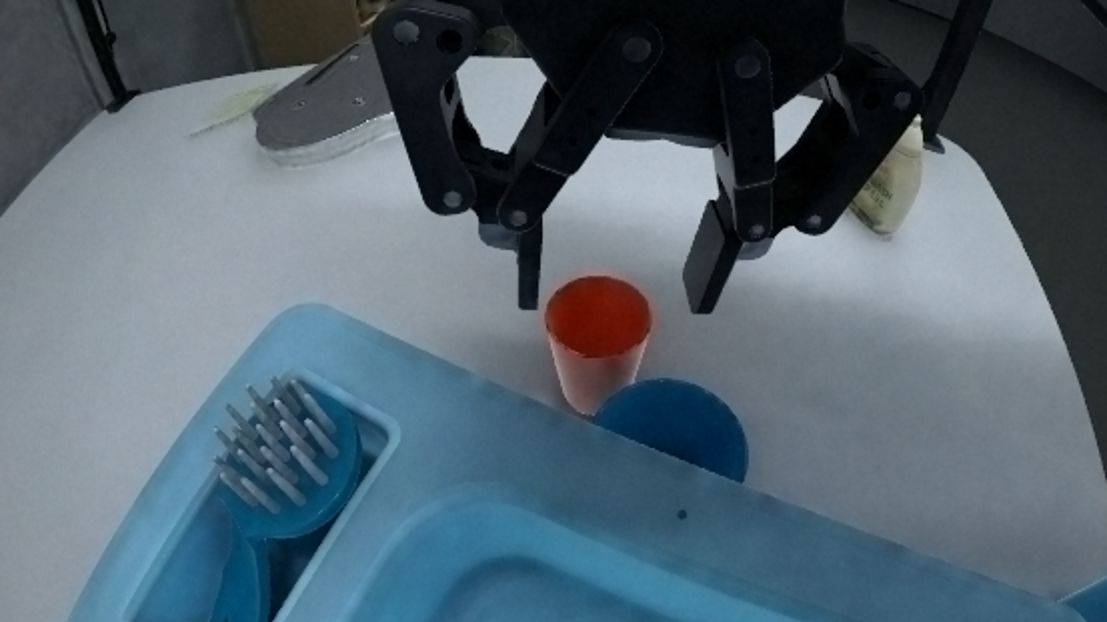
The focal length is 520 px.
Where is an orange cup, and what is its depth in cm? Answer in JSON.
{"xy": [589, 339], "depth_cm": 23.4}
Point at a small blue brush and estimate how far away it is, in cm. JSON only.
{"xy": [301, 433], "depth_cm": 10.7}
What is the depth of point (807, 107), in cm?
42.1
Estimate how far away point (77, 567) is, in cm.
14.9
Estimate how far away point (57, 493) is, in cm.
16.9
